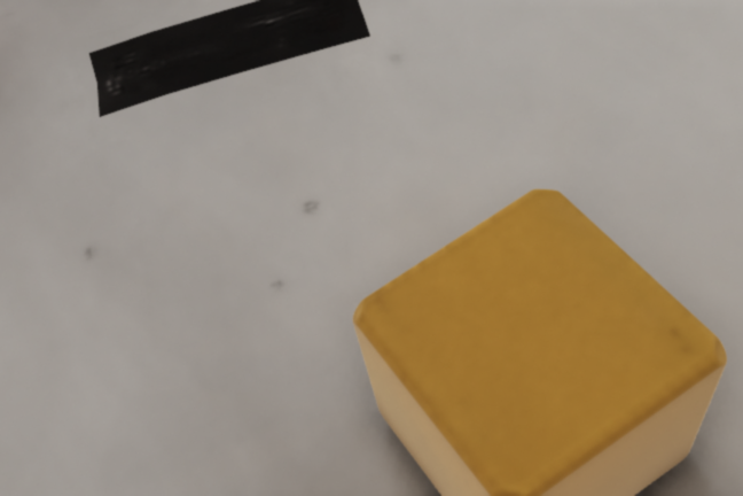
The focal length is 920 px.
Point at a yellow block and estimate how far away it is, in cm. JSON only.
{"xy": [483, 386], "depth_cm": 15.7}
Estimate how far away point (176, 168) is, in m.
0.263
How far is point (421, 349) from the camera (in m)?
0.163
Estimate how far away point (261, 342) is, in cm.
22.6
